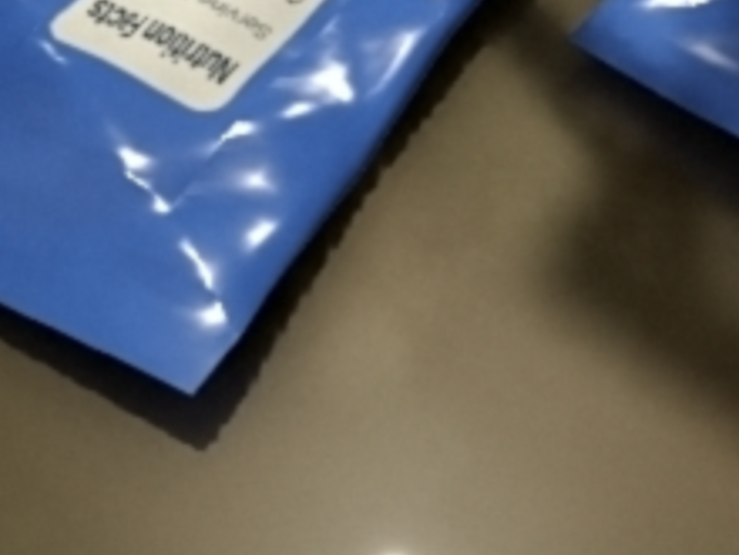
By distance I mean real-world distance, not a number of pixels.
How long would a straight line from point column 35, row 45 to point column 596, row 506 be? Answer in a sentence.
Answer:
I get 75mm.
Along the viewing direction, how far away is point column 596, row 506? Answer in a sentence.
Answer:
Point column 596, row 506 sits about 120mm away.
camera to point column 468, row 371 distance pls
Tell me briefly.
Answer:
About 128mm.
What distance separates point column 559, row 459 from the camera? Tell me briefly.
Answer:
About 123mm.
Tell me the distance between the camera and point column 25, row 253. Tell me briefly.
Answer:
Maybe 128mm.
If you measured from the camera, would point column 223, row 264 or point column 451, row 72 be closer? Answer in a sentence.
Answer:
Point column 223, row 264 is the nearer one.
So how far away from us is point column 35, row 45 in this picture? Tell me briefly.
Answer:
About 136mm from the camera.
